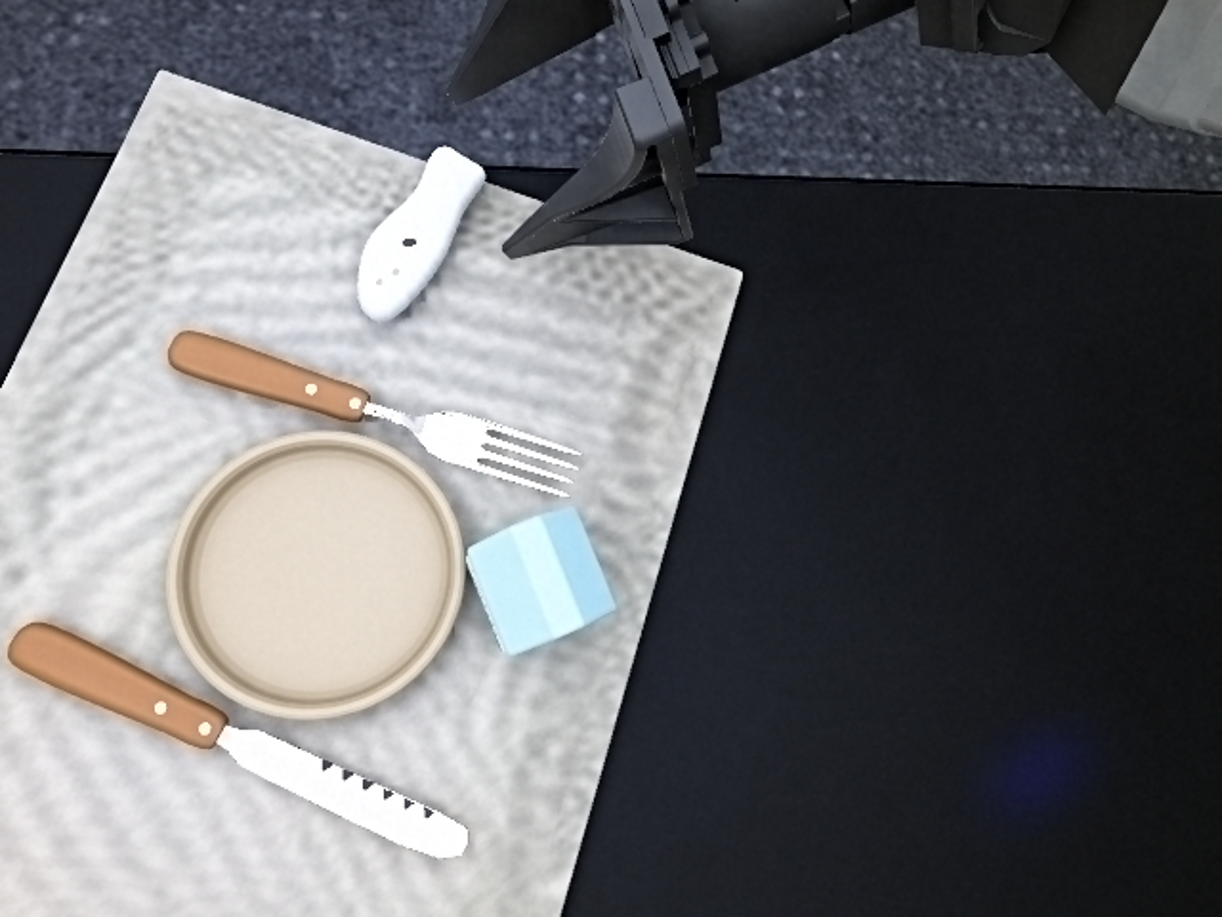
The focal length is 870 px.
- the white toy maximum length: 0.091 m
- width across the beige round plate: 0.124 m
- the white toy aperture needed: 0.032 m
